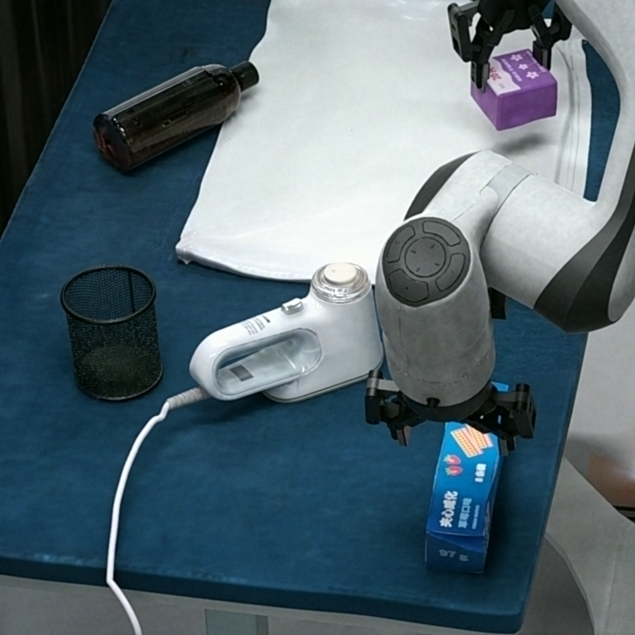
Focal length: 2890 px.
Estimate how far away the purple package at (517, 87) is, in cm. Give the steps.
Actual span ≈ 9.1 cm
Opposite edges: (474, 100), (554, 77)
Apparent span = √((554 - 474)² + (100 - 77)²) = 83 px
Distance = focal length · actual span / apparent span = 2890 · 9.1 / 83 = 316.9 cm
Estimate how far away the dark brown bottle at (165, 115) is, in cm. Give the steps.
Actual span ≈ 16.9 cm
Opposite edges: (98, 149), (239, 79)
Apparent span = √((239 - 98)² + (149 - 79)²) = 157 px
Distance = focal length · actual span / apparent span = 2890 · 16.9 / 157 = 311.1 cm
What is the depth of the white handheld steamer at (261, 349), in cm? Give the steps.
Actual span ≈ 18.9 cm
Opposite edges: (190, 373), (375, 312)
Apparent span = √((375 - 190)² + (373 - 312)²) = 195 px
Distance = focal length · actual span / apparent span = 2890 · 18.9 / 195 = 280.1 cm
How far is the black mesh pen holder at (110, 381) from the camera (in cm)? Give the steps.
Actual span ≈ 13.1 cm
Opposite edges: (105, 264), (117, 402)
Apparent span = √((117 - 105)² + (402 - 264)²) = 139 px
Distance = focal length · actual span / apparent span = 2890 · 13.1 / 139 = 272.4 cm
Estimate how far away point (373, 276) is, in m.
2.855
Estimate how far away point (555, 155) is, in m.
3.019
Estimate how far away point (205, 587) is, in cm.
254.4
